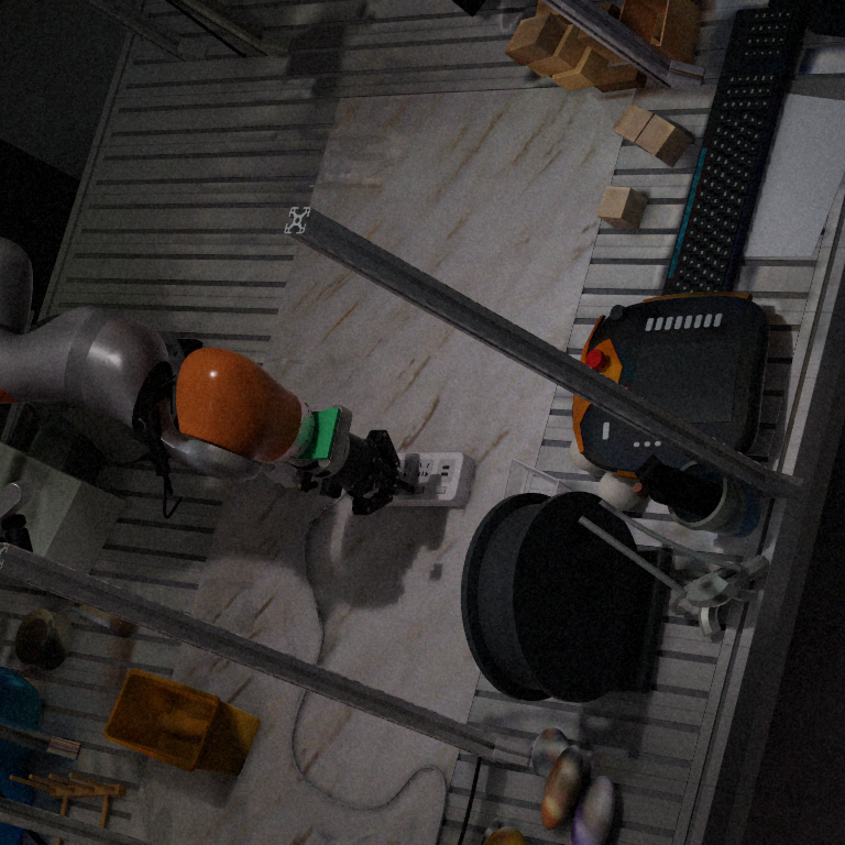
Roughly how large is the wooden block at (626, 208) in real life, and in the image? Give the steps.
Real size: about 6.1 cm
Edges: (601, 200), (643, 214)
Apparent size = sqrt((643 - 601)^2 + (214 - 200)^2) = 44 px
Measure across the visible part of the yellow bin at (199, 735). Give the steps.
Real size: about 11.3 cm
Edges: (167, 763), (197, 689)
Apparent size = sqrt((197 - 167)^2 + (763 - 689)^2) = 80 px
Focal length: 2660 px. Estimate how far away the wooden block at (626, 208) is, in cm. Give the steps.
Depth = focal length * real size / apparent size = 2660 * 6.1 / 44 = 368.8 cm
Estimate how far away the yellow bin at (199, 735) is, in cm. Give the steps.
Depth = focal length * real size / apparent size = 2660 * 11.3 / 80 = 375.7 cm
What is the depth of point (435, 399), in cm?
385.5
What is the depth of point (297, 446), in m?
3.555
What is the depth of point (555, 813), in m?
3.416
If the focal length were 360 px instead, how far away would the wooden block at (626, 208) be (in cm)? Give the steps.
Depth = focal length * real size / apparent size = 360 * 6.1 / 44 = 49.9 cm
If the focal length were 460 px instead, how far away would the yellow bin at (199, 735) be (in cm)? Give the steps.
Depth = focal length * real size / apparent size = 460 * 11.3 / 80 = 65.0 cm
